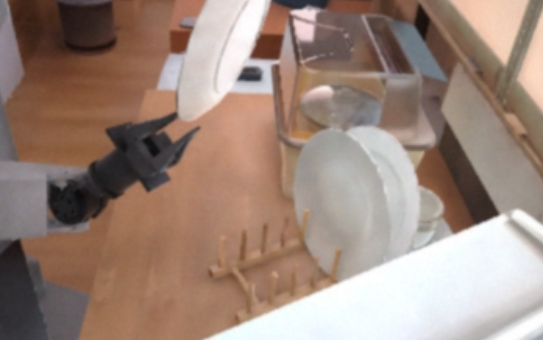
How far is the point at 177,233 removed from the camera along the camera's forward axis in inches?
39.79

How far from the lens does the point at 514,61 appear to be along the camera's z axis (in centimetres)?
85.4

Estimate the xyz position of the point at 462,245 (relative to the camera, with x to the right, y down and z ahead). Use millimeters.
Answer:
(227, 90, 641)

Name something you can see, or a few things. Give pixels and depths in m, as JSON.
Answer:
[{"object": "wooden plate rack", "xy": [236, 262], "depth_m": 0.939}]

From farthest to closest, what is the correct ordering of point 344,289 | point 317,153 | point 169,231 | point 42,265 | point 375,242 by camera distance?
point 42,265 → point 169,231 → point 317,153 → point 375,242 → point 344,289

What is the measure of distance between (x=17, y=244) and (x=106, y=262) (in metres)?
0.329

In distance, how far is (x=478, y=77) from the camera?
3.205 feet

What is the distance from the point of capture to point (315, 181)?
0.959 m

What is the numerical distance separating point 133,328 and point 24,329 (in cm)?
55.5

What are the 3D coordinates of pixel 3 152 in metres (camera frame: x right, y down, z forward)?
(-0.489, -0.033, 1.031)

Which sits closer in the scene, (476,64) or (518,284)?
(518,284)

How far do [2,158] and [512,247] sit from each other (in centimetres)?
87.9

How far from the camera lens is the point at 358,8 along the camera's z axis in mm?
2189

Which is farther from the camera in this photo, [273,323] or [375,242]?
[375,242]

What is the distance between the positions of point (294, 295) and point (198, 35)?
0.466 m

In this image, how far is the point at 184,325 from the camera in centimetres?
85.5

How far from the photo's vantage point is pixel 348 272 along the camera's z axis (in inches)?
35.27

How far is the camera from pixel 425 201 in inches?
39.91
